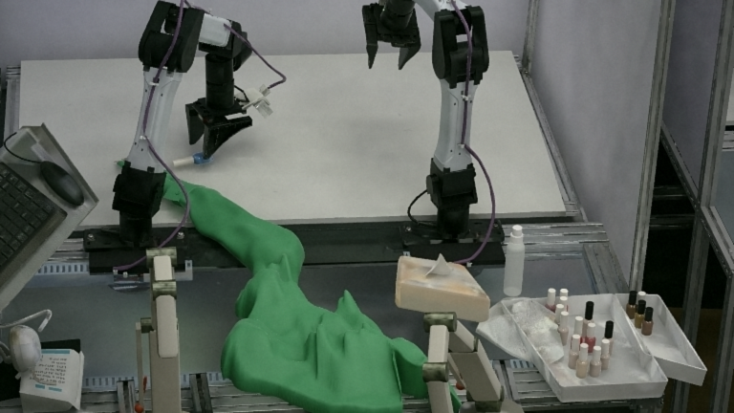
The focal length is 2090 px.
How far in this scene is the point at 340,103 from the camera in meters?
4.546

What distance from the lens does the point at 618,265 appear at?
13.188 ft

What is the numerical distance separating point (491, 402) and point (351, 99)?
1349 millimetres

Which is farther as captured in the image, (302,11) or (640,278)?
(302,11)

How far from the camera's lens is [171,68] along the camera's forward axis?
3911 millimetres

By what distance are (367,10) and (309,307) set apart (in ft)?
2.396

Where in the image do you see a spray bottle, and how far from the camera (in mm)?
[516, 247], 3857 mm

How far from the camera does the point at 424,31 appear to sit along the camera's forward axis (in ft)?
15.588

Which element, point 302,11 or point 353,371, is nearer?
point 353,371

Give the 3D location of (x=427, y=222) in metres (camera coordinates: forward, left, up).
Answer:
(4.100, -0.119, -0.031)

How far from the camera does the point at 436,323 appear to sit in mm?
3051

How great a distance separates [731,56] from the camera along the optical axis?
159.75 inches

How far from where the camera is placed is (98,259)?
395.5cm

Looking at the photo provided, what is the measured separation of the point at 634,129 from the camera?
12.750 feet

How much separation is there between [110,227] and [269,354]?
0.597m

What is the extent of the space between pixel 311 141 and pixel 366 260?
1.571ft

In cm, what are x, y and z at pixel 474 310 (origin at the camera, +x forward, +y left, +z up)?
(382.2, -19.6, -18.9)
